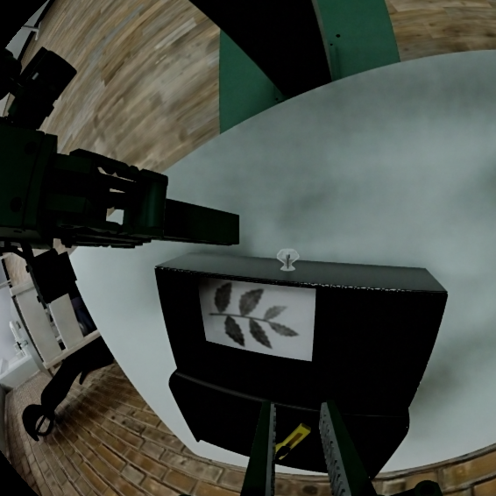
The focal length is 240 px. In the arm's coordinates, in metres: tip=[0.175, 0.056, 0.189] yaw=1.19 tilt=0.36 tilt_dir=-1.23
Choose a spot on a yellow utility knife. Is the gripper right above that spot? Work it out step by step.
Yellow utility knife: pixel (281, 450)
Going straight down, the gripper lands at: (321, 329)
Error right in the image: about -0.021 m
Error up in the image: about -0.140 m
Image right, in the arm's axes = (cos(yaw), sin(yaw)) = (cos(1.19), sin(1.19)) = (0.372, 0.928)
Image up, in the arm's axes = (-sin(yaw), cos(yaw)) = (-0.928, 0.372)
Move = error right * image right + error up * image up = -0.021 * (0.372, 0.928) + (-0.140) * (-0.928, 0.372) = (0.122, -0.072) m
New position = tip + move = (0.175, 0.056) + (0.122, -0.072) = (0.297, -0.016) m
Distance to move = sqrt(0.122^2 + (-0.072)^2) = 0.142 m
Lined up (within 0.02 m)? 0.142 >= 0.02, so no
